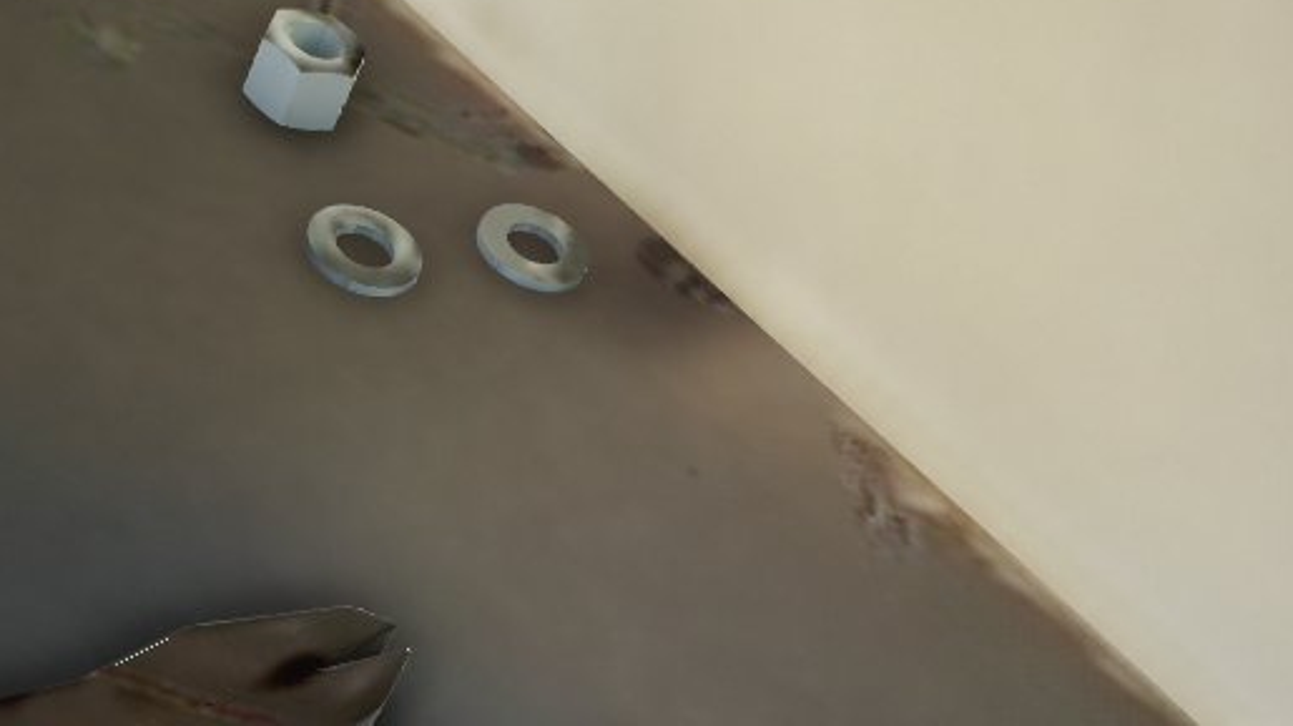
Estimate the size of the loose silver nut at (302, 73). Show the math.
Physical size ≈ 2.5 cm
Edges: (280, 125), (327, 15)
Size in the image = √((327 - 280)² + (125 - 15)²) = 120 px
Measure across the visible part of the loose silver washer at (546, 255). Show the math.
Physical size ≈ 2.3 cm
Edges: (479, 221), (584, 274)
Size in the image = √((584 - 479)² + (274 - 221)²) = 118 px
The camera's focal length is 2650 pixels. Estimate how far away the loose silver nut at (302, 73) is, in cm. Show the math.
Distance from the camera = focal length · physical size / size in the image = 2650 · 2.5 / 120 = 55.2 cm
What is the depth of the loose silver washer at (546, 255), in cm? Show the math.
Distance from the camera = focal length · physical size / size in the image = 2650 · 2.3 / 118 = 51.7 cm
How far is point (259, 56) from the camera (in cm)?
52.0
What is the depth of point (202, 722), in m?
0.387
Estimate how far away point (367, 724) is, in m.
0.403
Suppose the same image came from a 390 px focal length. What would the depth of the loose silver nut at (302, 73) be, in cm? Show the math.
Distance from the camera = focal length · physical size / size in the image = 390 · 2.5 / 120 = 8.1 cm
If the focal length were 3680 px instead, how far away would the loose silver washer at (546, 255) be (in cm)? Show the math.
Distance from the camera = focal length · physical size / size in the image = 3680 · 2.3 / 118 = 71.7 cm
